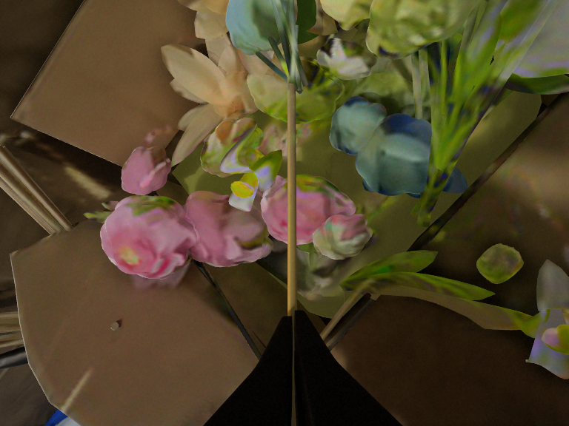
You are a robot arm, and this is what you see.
- Distance between the artificial flower sprig @ (552, 292) and the small blue green artificial flower @ (401, 157) please
Report lengths in mm. Format: JSON
- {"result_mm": 72}
- depth of the artificial flower sprig @ (552, 292)
Report lengths in mm. Format: JSON
- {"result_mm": 83}
- In terms of distance from the camera, by what margin does the spot at (146, 419) exceed the spot at (428, 285)? Report lengths in mm. Format: JSON
- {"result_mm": 28}
- Compute the norm of the vector from the spot at (146, 419) to the spot at (428, 285). Report lengths in mm. Format: JSON
- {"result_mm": 131}
- Depth-wise, how much farther is the spot at (62, 168) than the small blue green artificial flower @ (401, 157)? Report lengths in mm. Format: JSON
- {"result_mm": 76}
- Is the spot at (485, 100) or is the spot at (550, 329) the farther one from the camera? Format: JSON
- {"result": "spot at (485, 100)"}
